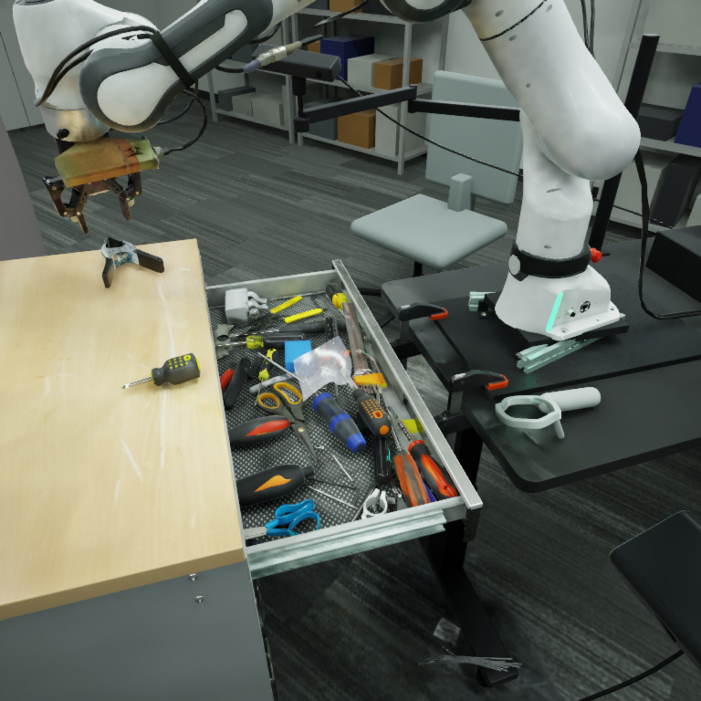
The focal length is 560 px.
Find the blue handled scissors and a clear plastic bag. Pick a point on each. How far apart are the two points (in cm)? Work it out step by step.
Blue handled scissors: pixel (298, 510), depth ≈ 69.2 cm
Clear plastic bag: pixel (330, 367), depth ≈ 92.2 cm
Offset in the image plane ≈ 17.3 cm
Depth offset = 92.2 − 69.2 = 23.0 cm
Distance = √(offset in the image plane² + depth offset²) = √(17.3² + 23.0²) = 28.8 cm
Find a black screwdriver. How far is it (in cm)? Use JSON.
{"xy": [279, 338], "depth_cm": 98.4}
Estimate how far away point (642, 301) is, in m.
1.014
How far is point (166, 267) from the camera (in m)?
0.988
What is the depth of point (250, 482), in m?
0.714
